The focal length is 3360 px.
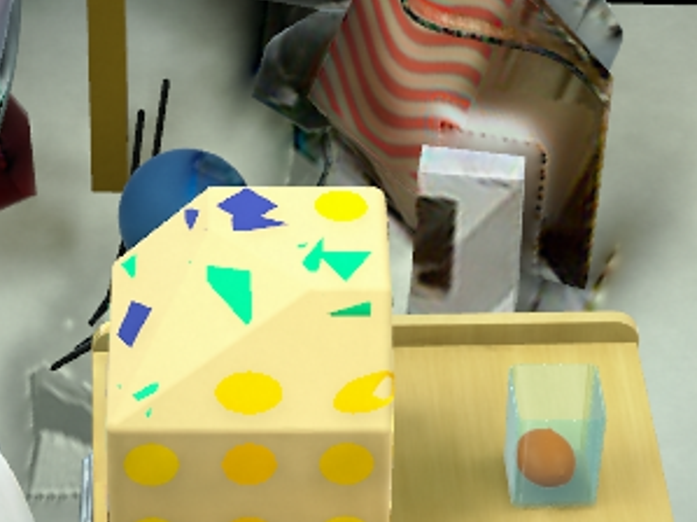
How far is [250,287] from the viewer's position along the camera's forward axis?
83.95 inches

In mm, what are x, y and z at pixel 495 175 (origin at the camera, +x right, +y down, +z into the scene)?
(169, -98, 3875)

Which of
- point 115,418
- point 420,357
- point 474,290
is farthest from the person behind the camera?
point 474,290

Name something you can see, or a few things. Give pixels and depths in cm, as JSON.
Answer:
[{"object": "colored toy block", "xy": [215, 471], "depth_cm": 212.5}]

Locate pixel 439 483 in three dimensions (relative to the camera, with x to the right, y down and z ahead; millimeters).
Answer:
(61, 149, 2248)

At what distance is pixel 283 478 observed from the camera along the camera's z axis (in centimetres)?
213.0

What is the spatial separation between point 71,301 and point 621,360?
1740mm

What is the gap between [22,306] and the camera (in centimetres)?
400.7

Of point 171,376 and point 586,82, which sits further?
point 586,82

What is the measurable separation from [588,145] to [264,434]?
187.4 cm

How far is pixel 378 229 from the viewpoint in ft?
7.123

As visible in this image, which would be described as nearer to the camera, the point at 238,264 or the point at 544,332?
the point at 238,264

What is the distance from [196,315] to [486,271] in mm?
1842

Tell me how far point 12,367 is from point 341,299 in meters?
1.841

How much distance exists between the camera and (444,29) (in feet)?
12.879

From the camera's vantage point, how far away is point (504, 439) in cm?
228.6

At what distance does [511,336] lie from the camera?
236.4cm

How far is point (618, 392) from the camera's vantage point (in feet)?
7.641
